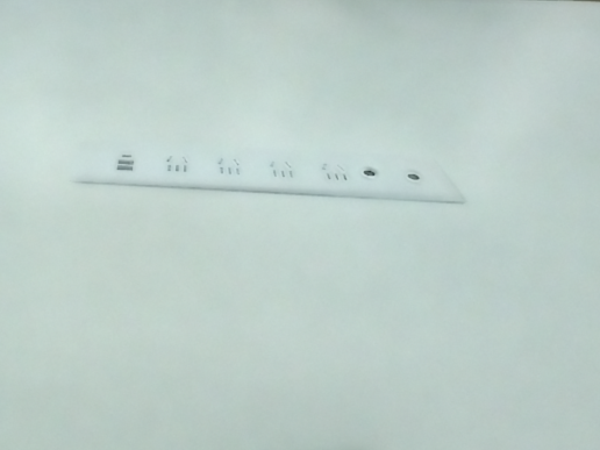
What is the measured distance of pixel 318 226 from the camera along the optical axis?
371mm

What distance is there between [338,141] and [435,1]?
573mm

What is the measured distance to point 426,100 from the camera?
60.2 cm

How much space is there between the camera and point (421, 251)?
0.372 m

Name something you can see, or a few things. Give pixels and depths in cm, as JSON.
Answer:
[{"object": "white power socket strip", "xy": [137, 157], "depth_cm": 39.5}]

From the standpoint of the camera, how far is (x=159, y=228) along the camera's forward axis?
0.328 meters

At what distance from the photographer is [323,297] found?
0.311 m

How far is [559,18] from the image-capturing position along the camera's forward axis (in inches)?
37.68

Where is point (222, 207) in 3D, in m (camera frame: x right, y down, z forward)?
(-0.061, -0.012, 0.365)

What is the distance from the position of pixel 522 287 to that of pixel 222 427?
0.727 ft

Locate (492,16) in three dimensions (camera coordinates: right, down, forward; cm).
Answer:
(24.4, -29.2, 92.3)

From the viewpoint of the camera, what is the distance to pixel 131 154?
39.8cm

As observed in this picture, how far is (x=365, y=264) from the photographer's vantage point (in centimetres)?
34.7

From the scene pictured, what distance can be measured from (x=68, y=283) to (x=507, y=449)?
0.236 m
